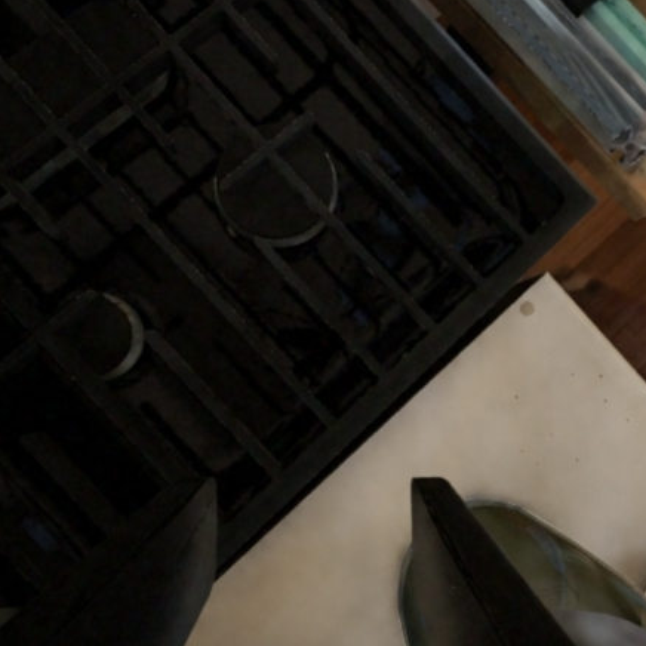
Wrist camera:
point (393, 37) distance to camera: 27.8 centimeters
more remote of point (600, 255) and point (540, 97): Point (600, 255)
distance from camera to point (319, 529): 22.9 centimeters
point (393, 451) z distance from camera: 23.5 centimeters
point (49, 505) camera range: 26.1 centimeters
